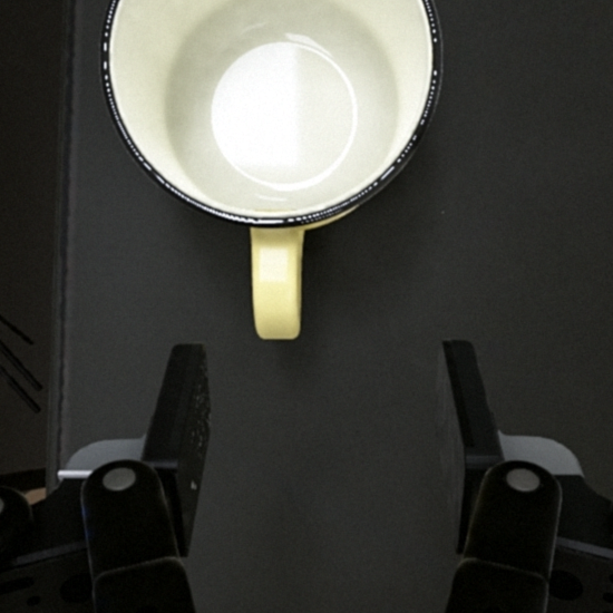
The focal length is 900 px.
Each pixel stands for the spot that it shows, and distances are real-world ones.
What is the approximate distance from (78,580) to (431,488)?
21.6 cm

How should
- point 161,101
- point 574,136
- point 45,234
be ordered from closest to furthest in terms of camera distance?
point 161,101 < point 574,136 < point 45,234

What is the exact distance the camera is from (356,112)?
1.078ft

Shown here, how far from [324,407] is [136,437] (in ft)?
0.232

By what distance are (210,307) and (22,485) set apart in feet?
0.364

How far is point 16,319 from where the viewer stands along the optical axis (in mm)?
729

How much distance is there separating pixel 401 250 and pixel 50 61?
0.591 m

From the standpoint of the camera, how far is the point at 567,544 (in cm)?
13.1

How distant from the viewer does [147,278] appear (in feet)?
1.099

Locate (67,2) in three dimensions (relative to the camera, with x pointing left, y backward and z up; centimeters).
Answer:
(8.9, -33.4, 11.3)

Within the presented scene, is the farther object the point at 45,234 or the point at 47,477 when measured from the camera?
the point at 45,234

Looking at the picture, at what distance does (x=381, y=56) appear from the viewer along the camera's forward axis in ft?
1.043

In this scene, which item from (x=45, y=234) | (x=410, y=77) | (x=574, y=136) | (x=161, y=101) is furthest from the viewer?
(x=45, y=234)

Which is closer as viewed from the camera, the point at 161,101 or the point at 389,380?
the point at 161,101

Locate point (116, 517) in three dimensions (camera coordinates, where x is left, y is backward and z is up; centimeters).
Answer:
(2.7, -13.0, -3.0)

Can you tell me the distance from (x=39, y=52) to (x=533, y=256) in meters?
0.591

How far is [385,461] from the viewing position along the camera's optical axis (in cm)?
33.5

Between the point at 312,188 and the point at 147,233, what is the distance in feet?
0.209

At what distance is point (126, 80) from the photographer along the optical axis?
0.260 meters

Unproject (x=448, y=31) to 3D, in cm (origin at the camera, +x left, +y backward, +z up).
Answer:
(-5.3, -33.2, 10.2)

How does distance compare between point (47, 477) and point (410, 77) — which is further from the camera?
point (47, 477)

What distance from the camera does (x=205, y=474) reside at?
336 mm

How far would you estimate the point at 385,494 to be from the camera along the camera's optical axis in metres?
0.335
